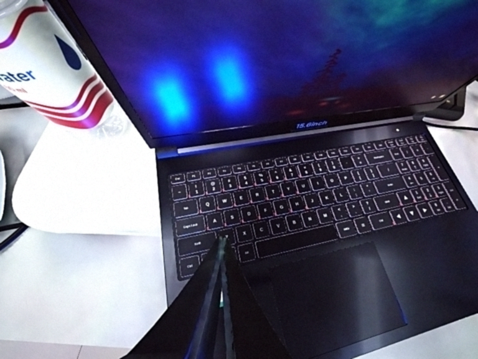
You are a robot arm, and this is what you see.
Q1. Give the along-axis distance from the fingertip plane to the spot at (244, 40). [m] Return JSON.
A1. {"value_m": 0.062}

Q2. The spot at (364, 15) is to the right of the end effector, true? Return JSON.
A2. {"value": true}

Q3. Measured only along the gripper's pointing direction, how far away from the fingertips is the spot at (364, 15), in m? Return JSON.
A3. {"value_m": 0.070}

